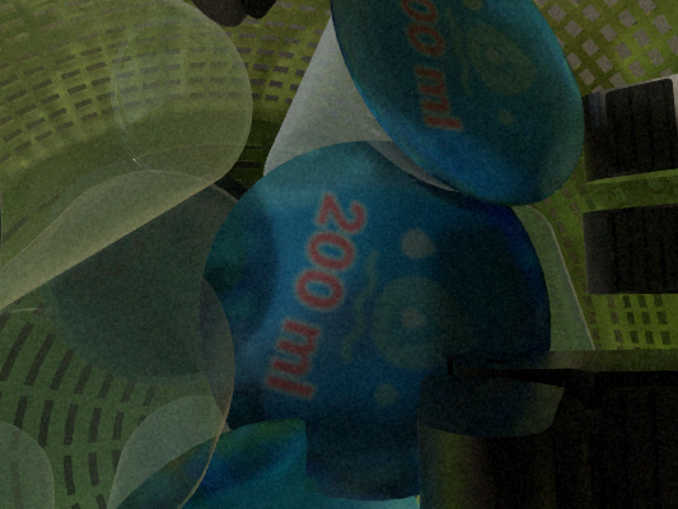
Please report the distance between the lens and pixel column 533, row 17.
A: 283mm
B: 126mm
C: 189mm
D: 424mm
B: 126mm
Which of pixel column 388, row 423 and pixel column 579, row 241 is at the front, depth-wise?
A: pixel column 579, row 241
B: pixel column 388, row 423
B: pixel column 388, row 423
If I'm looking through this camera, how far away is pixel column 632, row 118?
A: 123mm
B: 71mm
A: 123mm
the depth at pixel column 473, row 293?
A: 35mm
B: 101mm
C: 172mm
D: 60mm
B: 101mm
